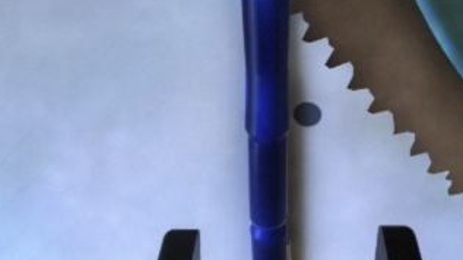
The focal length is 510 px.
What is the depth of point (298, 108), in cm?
12.1
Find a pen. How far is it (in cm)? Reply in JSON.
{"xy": [270, 244], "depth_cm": 13.4}
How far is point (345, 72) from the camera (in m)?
0.115
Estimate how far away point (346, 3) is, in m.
0.131
